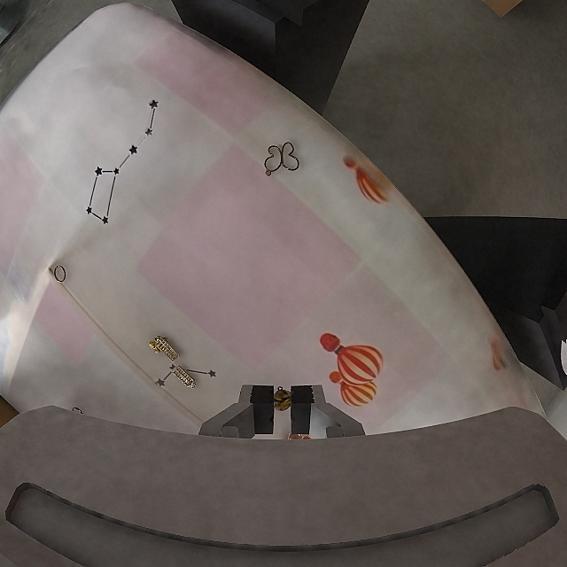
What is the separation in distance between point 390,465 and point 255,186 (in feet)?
0.485

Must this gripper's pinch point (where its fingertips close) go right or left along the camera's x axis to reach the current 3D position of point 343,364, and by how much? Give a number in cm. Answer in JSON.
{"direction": "right", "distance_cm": 4.0}

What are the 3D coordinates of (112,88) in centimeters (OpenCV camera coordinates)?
(-11.8, -13.4, 13.7)

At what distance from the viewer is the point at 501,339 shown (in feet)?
0.609

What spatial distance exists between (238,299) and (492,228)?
0.380m

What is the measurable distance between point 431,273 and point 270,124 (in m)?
0.138

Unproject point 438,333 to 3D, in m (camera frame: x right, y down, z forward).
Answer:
(0.109, 0.035, 0.176)

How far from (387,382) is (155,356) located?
163mm

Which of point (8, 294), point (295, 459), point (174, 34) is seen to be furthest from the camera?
point (8, 294)

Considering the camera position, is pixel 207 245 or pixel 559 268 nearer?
pixel 207 245

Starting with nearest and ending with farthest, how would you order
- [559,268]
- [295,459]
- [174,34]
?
1. [295,459]
2. [174,34]
3. [559,268]

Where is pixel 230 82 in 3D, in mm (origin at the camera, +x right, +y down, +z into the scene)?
(-33, -124, 143)

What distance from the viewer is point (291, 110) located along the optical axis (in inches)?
5.89

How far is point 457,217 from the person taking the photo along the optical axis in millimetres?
442

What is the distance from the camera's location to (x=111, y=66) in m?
0.133

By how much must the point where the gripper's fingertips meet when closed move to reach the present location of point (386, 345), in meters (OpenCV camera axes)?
(0.069, -0.013, 0.047)

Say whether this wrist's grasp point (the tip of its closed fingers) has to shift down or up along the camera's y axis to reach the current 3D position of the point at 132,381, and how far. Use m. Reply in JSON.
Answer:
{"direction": "down", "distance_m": 0.019}

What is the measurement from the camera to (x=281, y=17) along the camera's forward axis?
132mm

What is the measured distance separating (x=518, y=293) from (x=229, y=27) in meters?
0.376

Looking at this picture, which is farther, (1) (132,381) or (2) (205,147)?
(1) (132,381)

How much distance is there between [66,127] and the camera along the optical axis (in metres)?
0.140

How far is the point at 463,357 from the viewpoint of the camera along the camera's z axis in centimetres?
18.1

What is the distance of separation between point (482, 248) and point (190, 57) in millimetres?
400

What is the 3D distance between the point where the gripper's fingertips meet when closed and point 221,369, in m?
0.064

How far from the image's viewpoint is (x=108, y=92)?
0.451ft

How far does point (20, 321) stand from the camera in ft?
0.560
